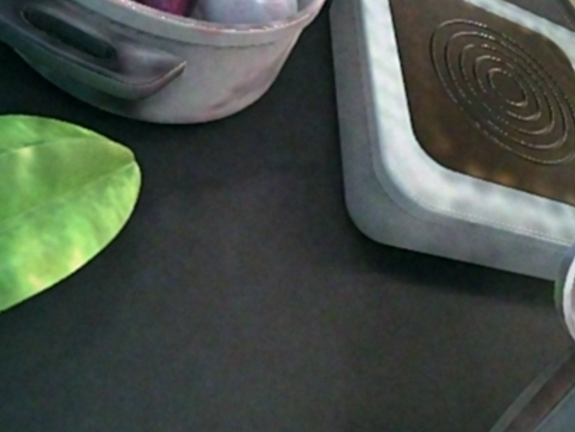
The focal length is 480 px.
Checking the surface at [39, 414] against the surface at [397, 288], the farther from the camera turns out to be the surface at [397, 288].
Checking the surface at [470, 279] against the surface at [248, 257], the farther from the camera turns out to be the surface at [470, 279].
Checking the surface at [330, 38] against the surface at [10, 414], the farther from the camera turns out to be the surface at [330, 38].
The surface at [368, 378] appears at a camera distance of 15.6 centimetres.
